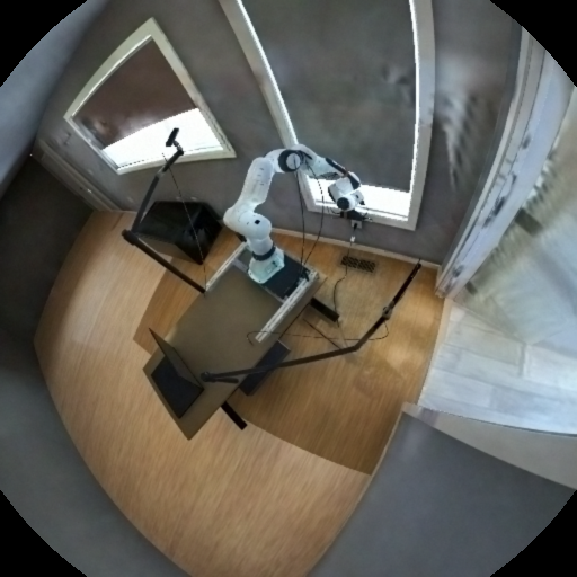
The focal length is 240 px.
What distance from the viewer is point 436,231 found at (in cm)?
139.3

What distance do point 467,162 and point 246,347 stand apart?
147.2 cm

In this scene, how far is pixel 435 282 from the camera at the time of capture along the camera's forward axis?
1.722 meters

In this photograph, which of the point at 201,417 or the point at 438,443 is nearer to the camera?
the point at 438,443

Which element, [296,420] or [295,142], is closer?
[295,142]

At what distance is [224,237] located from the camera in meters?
2.580

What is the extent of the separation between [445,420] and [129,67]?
2487 millimetres

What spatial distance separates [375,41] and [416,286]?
169.1cm

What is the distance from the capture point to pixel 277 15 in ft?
1.710

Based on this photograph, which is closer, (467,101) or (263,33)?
(467,101)

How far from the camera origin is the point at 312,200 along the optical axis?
1.671m

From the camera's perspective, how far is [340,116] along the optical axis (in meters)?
0.956

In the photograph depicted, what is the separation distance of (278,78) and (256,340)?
4.359 ft

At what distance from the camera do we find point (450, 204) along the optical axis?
44.63 inches

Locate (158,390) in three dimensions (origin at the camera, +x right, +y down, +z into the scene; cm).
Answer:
(-80.9, 63.4, 126.4)

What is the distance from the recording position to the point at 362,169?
1.229m

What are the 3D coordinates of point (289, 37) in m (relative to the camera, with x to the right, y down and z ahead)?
(0.002, -1.050, 0.623)
